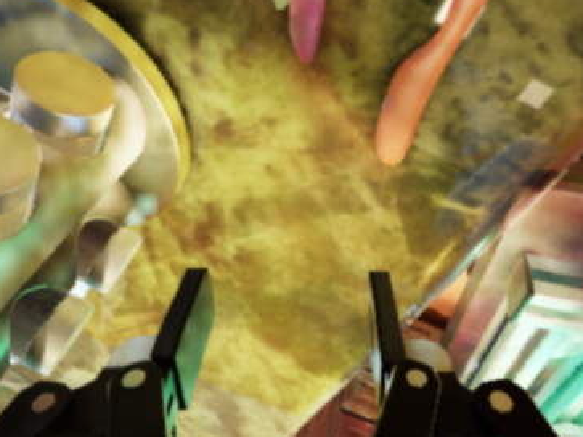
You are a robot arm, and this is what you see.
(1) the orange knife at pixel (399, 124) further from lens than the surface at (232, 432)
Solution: no
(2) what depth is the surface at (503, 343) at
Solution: 34 centimetres
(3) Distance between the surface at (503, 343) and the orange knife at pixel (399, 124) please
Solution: 20 centimetres
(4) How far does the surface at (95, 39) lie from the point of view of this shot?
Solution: 25 centimetres
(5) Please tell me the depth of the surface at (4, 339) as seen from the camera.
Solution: 24 centimetres
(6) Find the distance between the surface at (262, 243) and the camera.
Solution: 37 centimetres
